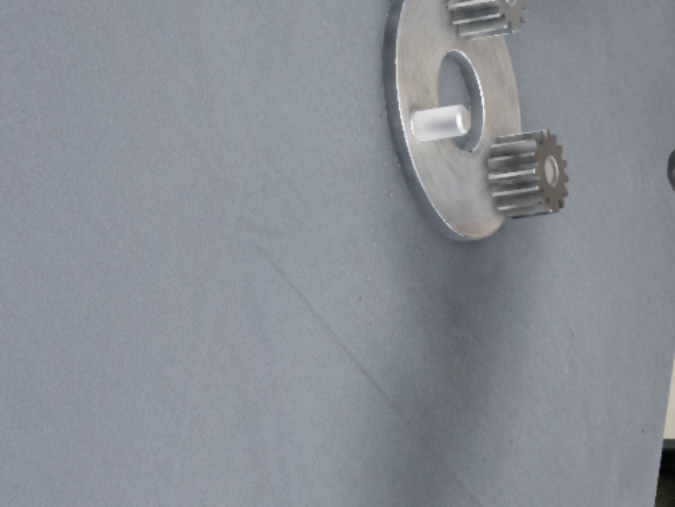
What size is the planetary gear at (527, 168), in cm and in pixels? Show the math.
Physical size ≈ 4.1 cm
Edges: (522, 133), (534, 215)
Size in the image = √((534 − 522)² + (215 − 133)²) = 83 px
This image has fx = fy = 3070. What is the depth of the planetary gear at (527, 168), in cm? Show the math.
Distance = focal length × physical size ÷ size in the image = 3070 × 4.1 ÷ 83 = 151.7 cm
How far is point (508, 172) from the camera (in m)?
1.522
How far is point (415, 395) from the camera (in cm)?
145.0
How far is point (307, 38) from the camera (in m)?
1.393
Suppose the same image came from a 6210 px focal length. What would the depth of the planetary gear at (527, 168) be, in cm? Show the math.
Distance = focal length × physical size ÷ size in the image = 6210 × 4.1 ÷ 83 = 306.8 cm
